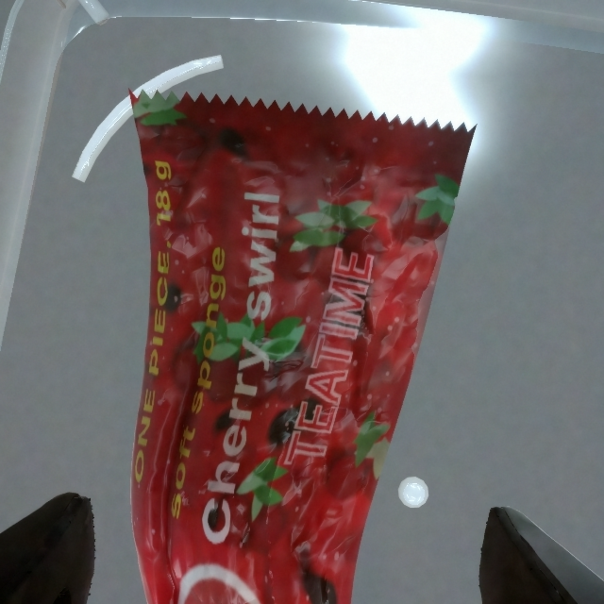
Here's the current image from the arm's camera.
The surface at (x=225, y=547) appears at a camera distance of 11 centimeters.
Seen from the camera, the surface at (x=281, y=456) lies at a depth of 10 centimeters.
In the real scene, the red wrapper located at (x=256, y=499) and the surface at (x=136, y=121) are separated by 7 centimeters, point to point.
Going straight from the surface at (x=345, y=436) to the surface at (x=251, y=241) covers 4 centimeters.
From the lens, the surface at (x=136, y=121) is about 11 centimeters away.
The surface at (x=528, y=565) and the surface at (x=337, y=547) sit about 4 centimeters from each other.
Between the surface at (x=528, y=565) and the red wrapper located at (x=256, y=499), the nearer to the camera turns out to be the surface at (x=528, y=565).
